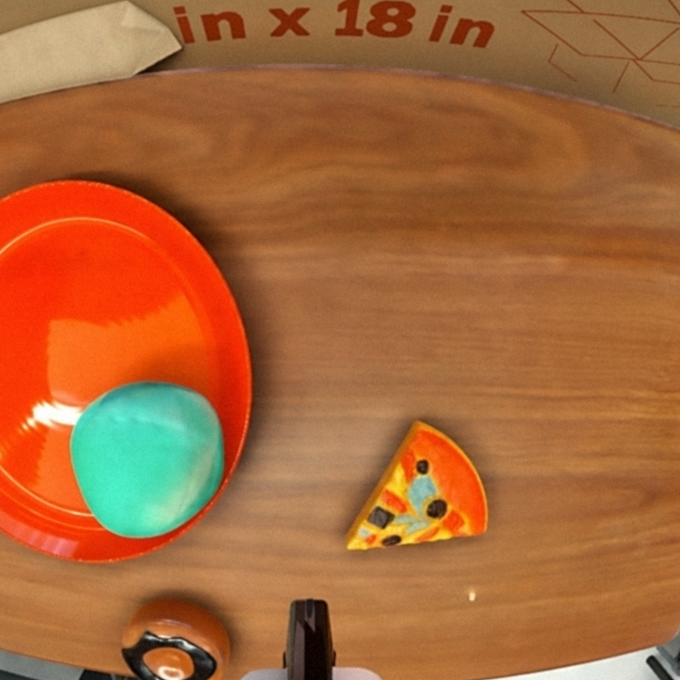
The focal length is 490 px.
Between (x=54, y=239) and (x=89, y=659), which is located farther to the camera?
(x=89, y=659)

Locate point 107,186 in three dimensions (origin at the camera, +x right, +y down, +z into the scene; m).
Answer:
(-0.097, -0.068, 0.187)

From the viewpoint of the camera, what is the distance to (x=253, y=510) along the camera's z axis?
0.749ft

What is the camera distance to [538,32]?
20.4 cm

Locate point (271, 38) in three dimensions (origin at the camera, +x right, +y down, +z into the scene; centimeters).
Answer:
(-3.1, -15.5, 21.8)

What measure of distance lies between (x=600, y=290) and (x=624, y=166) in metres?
0.070

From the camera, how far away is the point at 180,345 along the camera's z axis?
0.216m

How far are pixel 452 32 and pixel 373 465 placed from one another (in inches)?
8.69

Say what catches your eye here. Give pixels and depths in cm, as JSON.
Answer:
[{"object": "doughnut toy", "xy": [176, 658], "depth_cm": 21.1}, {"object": "pizza slice toy", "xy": [432, 504], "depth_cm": 21.5}, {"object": "green ball toy", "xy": [160, 434], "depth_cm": 16.5}]

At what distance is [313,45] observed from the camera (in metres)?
0.227

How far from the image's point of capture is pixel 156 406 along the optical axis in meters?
0.173

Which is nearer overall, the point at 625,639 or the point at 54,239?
the point at 54,239

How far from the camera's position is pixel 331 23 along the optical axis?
0.209 metres

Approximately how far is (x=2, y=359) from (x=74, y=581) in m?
0.132

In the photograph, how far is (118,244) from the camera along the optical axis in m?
0.209

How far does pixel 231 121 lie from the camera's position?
0.210 meters

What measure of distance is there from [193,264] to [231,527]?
129mm
